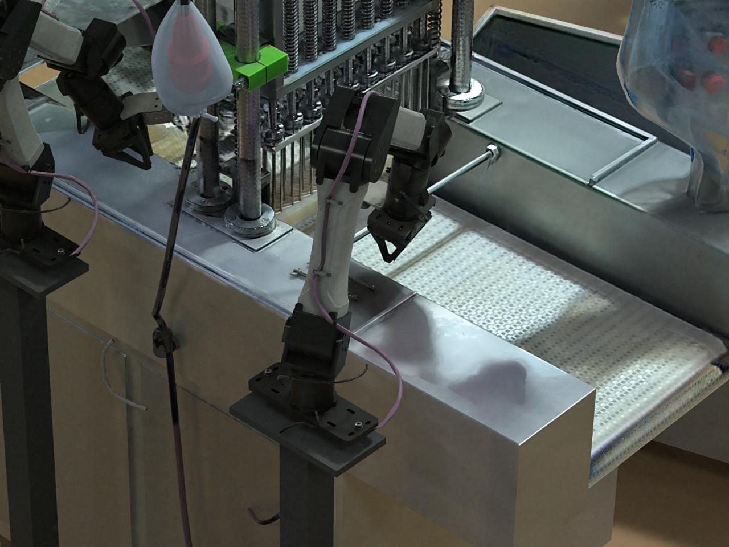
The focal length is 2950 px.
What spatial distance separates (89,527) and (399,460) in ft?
2.911

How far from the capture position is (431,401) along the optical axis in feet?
14.013

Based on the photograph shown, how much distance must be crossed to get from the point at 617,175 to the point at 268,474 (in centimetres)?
74.0

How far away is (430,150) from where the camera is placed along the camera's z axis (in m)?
4.299

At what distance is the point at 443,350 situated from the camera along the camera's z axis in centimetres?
435.8

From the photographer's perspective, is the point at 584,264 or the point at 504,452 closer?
the point at 504,452

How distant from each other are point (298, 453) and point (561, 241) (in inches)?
33.49

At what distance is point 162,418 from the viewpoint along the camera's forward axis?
15.706 ft

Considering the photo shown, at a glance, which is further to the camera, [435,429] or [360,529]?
[360,529]

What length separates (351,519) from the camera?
15.073 ft

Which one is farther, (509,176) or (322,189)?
(509,176)

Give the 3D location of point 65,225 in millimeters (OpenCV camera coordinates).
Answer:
(-478, -77, 4708)

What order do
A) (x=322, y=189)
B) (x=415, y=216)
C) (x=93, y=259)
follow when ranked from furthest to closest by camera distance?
(x=93, y=259) > (x=415, y=216) > (x=322, y=189)

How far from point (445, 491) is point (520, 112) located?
2.689ft

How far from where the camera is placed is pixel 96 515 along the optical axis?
504.7cm

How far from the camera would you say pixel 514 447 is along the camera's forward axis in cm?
418.9

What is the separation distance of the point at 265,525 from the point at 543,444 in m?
0.656

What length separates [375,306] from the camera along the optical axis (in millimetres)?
4443

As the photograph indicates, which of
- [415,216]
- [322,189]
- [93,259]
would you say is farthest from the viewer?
[93,259]

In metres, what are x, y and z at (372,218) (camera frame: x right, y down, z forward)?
(0.011, -0.082, 4.393)

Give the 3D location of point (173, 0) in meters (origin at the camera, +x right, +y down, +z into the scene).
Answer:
(-0.340, -0.486, 5.254)

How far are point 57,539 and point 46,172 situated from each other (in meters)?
0.729

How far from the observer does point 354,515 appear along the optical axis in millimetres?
4598
